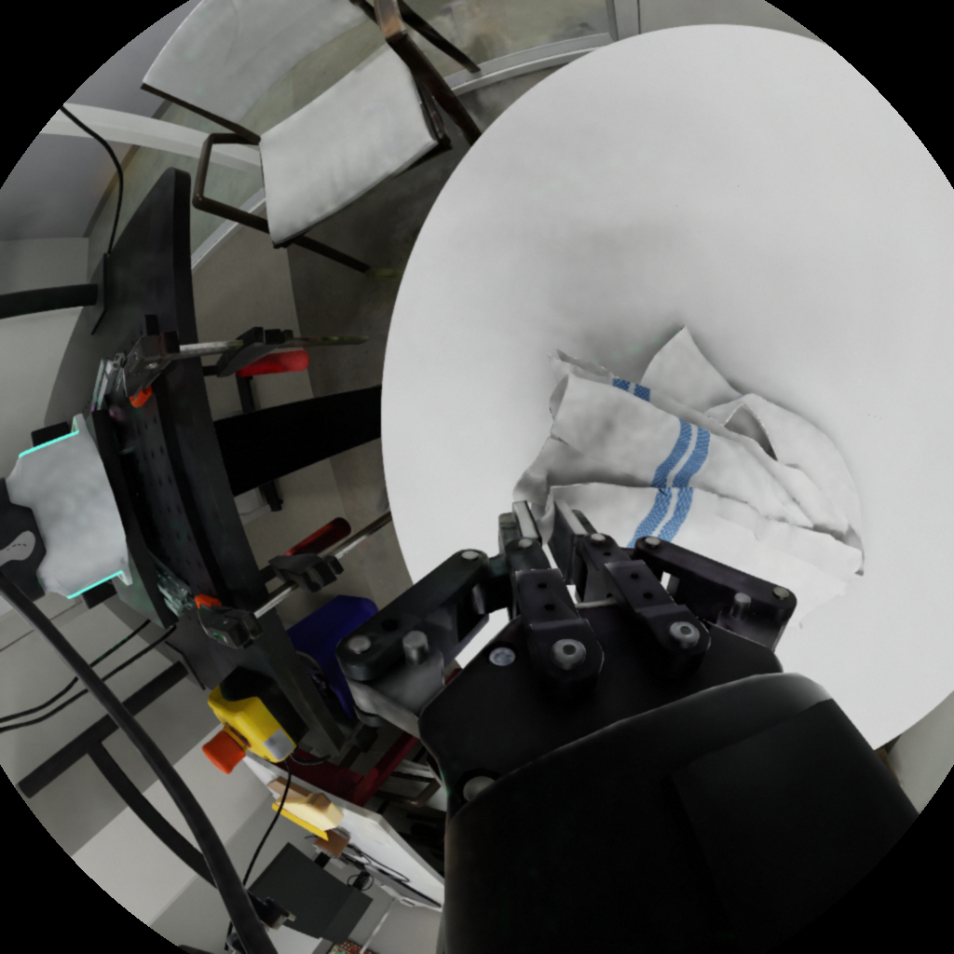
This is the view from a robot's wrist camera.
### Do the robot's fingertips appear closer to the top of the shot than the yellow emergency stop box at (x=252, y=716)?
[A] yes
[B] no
[A] yes

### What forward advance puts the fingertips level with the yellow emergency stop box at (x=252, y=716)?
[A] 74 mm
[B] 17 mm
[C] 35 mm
[C] 35 mm

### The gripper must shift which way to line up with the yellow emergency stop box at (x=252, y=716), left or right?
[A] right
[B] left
[B] left

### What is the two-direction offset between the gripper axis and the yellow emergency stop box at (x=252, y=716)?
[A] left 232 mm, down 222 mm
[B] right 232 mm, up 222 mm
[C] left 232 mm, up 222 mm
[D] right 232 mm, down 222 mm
[A] left 232 mm, down 222 mm

